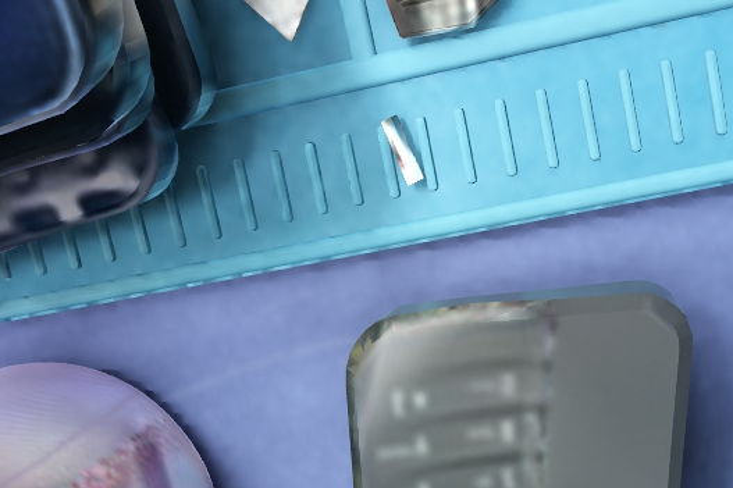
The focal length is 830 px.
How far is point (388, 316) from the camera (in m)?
0.123
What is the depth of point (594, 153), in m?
0.140
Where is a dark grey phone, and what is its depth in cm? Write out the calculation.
Position in the image: (472, 420)
Edges: (352, 473), (681, 473)
Size in pixels = 681 - 352 = 329 px
Actual size ≈ 4.8 cm
Distance from the camera = focal length × actual size / size in pixels = 830 × 4.8 / 329 = 12.1 cm
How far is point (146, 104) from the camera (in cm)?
12.1
